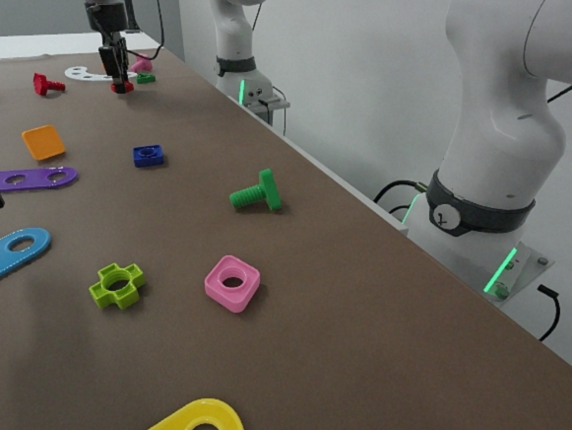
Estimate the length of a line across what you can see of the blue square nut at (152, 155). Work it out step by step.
Physical size ≈ 4.4 cm
Edges: (133, 158), (163, 154)
Size in the image = √((163 − 133)² + (158 − 154)²) = 30 px
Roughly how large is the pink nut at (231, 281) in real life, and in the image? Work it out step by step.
Physical size ≈ 4.5 cm
Edges: (212, 269), (252, 295)
Size in the image = √((252 − 212)² + (295 − 269)²) = 48 px
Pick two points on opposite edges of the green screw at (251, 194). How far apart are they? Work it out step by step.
Physical size ≈ 5.8 cm
Edges: (231, 201), (276, 187)
Size in the image = √((276 − 231)² + (201 − 187)²) = 47 px
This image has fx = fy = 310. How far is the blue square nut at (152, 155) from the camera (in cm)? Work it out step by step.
Depth = focal length × physical size ÷ size in the image = 310 × 4.4 ÷ 30 = 45.5 cm
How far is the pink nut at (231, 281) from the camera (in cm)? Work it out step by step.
Depth = focal length × physical size ÷ size in the image = 310 × 4.5 ÷ 48 = 29.1 cm
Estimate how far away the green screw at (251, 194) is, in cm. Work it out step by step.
Depth = focal length × physical size ÷ size in the image = 310 × 5.8 ÷ 47 = 38.3 cm
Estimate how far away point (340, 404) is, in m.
0.218
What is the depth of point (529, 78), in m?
0.345
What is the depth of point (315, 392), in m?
0.225
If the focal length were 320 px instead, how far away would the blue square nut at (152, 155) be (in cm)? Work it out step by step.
Depth = focal length × physical size ÷ size in the image = 320 × 4.4 ÷ 30 = 46.9 cm
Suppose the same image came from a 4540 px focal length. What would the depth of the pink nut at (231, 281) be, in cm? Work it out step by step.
Depth = focal length × physical size ÷ size in the image = 4540 × 4.5 ÷ 48 = 425.6 cm
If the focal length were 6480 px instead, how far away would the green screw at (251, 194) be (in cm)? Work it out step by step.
Depth = focal length × physical size ÷ size in the image = 6480 × 5.8 ÷ 47 = 799.7 cm
